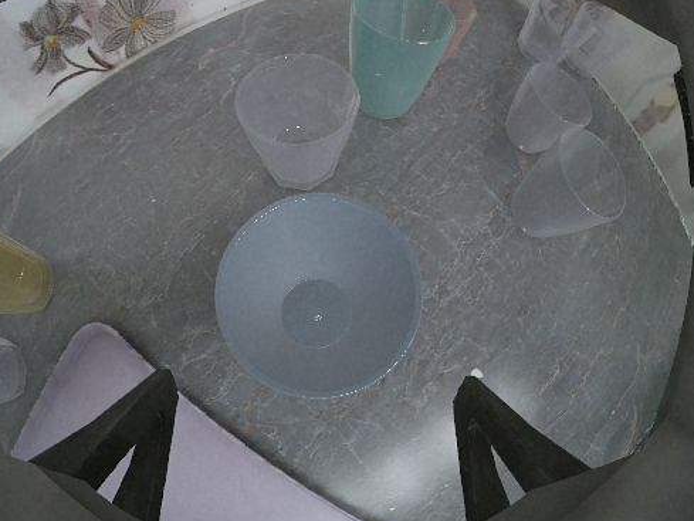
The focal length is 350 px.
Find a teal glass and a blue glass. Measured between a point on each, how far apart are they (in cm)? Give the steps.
Teal glass: at (382, 57), depth ≈ 21.8 cm
Blue glass: at (337, 263), depth ≈ 22.4 cm
Gap in the image plane ≈ 15.4 cm
Depth gap = 22.4 - 21.8 = 0.6 cm
Straight-line distance = sqrt(gap in the image plane^2 + depth gap^2) = sqrt(15.4^2 + 0.6^2) = 15.4 cm
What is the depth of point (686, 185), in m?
0.306
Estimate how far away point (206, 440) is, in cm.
24.7
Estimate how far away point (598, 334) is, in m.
0.260
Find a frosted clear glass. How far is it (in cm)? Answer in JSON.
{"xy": [541, 206], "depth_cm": 23.0}
